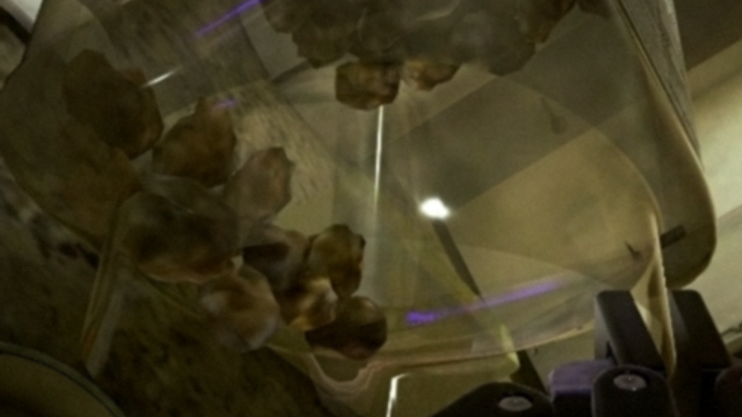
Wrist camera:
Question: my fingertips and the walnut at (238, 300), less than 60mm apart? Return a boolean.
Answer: false

